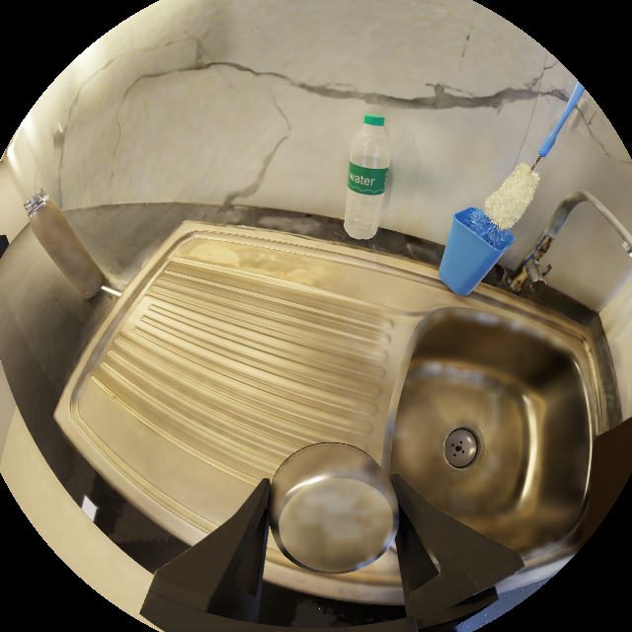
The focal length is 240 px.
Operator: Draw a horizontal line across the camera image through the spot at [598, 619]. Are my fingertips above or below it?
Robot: above
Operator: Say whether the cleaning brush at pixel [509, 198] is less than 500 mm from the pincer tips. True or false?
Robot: true
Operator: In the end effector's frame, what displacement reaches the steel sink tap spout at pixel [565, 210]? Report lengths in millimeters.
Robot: right 361 mm / up 208 mm / forward 154 mm
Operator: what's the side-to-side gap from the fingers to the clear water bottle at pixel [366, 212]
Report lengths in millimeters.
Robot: right 71 mm
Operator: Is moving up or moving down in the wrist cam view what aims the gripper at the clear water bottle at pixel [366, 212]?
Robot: up
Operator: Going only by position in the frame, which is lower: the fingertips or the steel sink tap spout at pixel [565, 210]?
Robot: the fingertips
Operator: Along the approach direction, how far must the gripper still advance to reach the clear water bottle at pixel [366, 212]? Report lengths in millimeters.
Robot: around 296 mm
